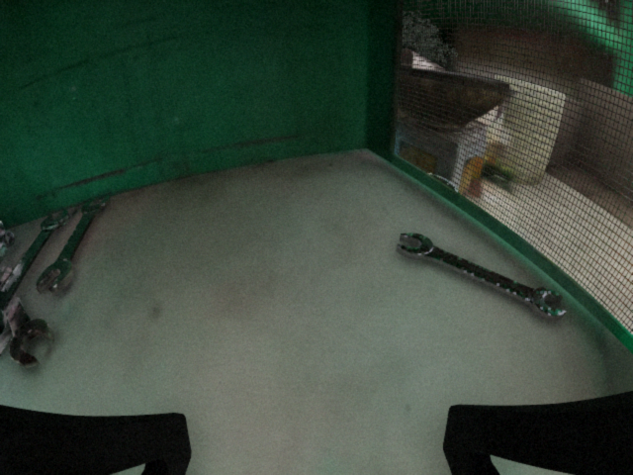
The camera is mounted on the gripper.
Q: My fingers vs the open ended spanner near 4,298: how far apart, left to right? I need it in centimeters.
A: 22.1 left
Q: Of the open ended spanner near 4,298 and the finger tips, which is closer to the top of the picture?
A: the open ended spanner near 4,298
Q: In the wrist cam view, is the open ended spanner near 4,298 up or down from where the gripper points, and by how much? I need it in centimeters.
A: 1.4 up
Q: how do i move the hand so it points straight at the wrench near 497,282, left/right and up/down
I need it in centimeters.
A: 10.5 right, 3.3 up
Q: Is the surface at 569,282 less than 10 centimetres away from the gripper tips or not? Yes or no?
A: no
